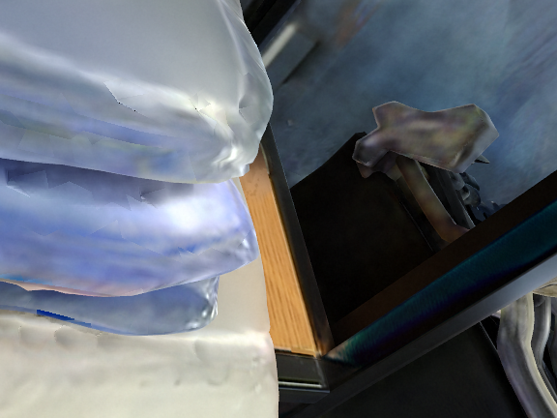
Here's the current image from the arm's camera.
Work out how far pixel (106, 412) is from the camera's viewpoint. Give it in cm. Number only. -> 15.2
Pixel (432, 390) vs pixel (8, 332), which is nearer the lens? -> pixel (8, 332)
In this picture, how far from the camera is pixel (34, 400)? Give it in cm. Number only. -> 13.4
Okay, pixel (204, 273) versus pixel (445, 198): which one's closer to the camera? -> pixel (204, 273)
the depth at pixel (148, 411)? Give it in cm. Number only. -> 16.1
